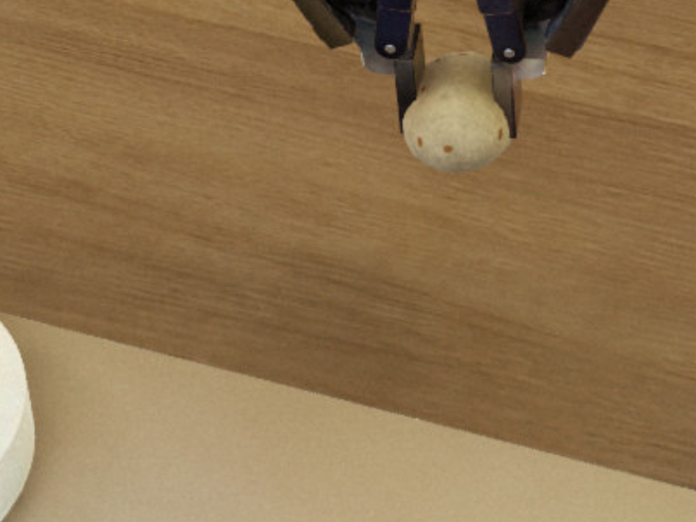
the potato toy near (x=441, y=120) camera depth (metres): 1.3
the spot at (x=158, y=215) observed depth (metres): 1.4
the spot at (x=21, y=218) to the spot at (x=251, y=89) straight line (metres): 0.1
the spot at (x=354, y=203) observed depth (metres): 1.4
